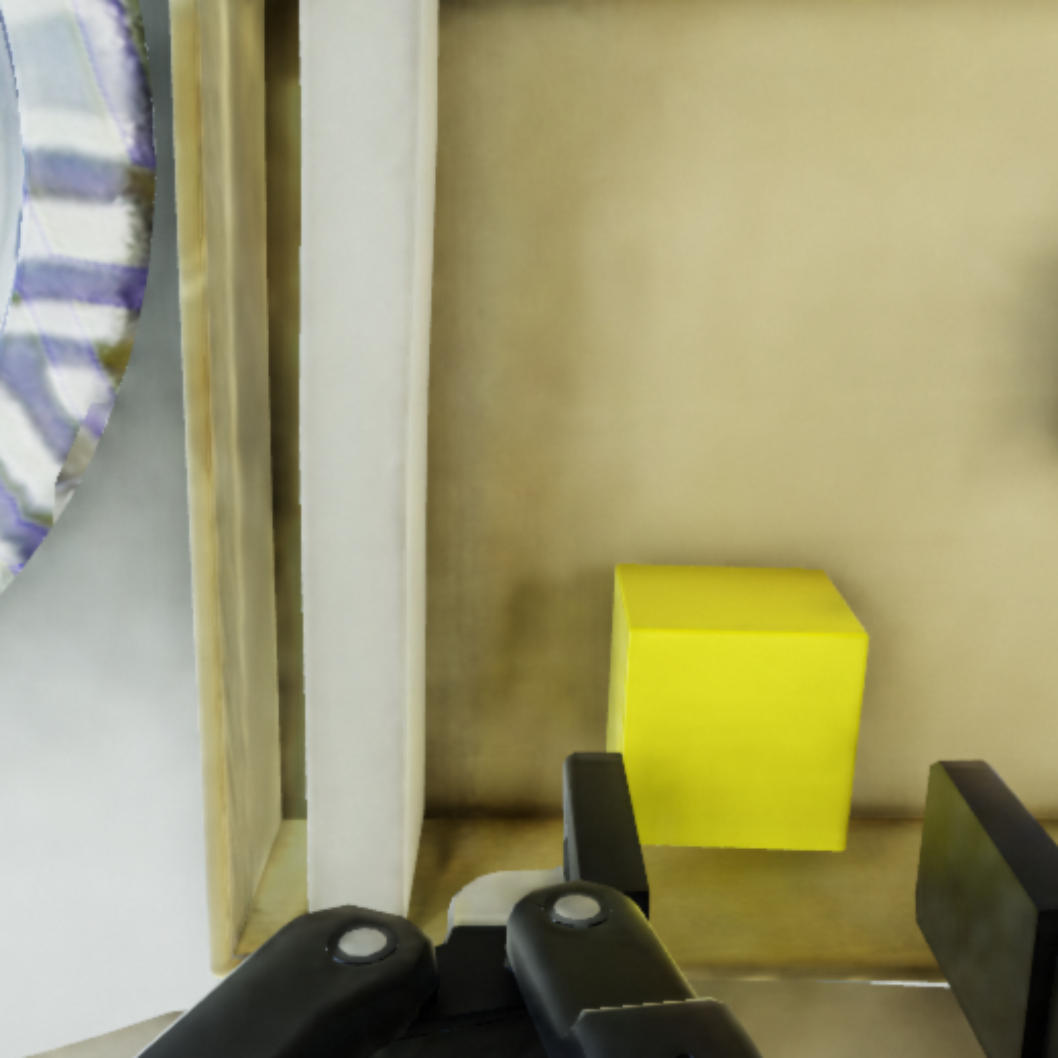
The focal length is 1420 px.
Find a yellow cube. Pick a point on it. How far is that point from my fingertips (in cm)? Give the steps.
Where the fingertips would meet: at (768, 822), depth ≈ 17.0 cm
Yellow cube: at (763, 727), depth ≈ 17.6 cm
Forward = object depth − fingertip depth = 17.6 − 17.0 = 0.6 cm
Right of the fingertips ≈ 0.1 cm
Down from the fingertips ≈ -1.1 cm
Distance = √(forward² + right² + down²) = √(0.6² + 0.1² + (-1.1)²) = 1.3 cm
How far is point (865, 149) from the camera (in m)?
0.18
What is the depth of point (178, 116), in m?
0.14
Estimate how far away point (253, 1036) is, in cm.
10.5
